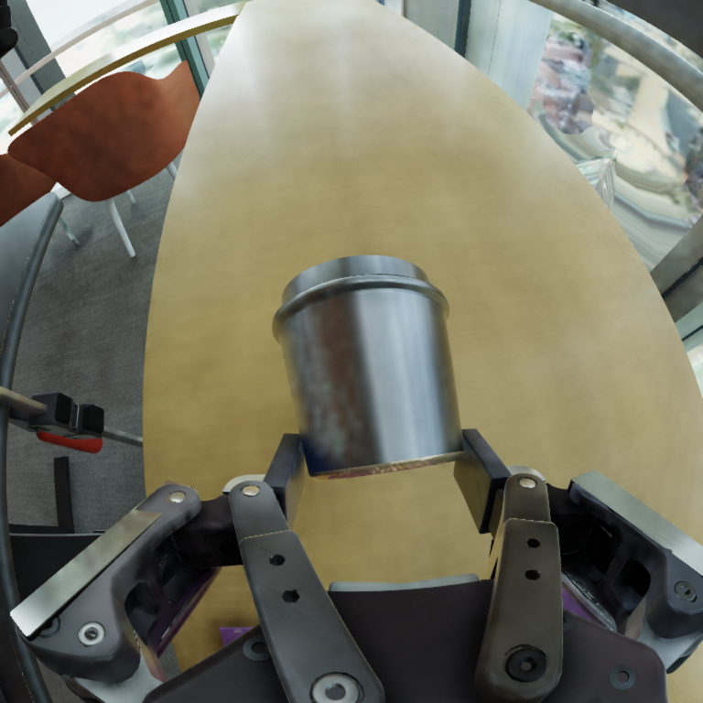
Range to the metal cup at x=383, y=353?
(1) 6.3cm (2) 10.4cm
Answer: (2)
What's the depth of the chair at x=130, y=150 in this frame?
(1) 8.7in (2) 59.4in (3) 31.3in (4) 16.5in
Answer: (3)
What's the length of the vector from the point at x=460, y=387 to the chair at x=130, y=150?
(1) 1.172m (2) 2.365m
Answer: (1)
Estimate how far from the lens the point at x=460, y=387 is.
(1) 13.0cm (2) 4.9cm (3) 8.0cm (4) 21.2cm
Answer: (4)
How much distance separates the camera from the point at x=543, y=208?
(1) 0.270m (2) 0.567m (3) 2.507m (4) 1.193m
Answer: (1)
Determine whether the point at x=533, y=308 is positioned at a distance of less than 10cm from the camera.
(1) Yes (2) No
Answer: (2)
